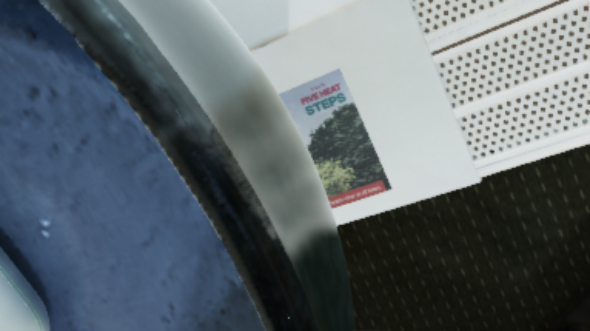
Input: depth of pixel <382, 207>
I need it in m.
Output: Close to 0.369 meters.
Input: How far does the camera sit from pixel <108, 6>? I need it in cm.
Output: Roughly 6.0 centimeters from the viewpoint.
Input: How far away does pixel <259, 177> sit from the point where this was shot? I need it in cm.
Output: 6.9 centimeters or so.
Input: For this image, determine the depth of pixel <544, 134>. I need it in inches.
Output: Around 12.9 inches.
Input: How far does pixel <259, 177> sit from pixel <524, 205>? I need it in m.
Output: I'd say 0.959 meters.
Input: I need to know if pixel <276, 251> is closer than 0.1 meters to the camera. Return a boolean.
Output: true
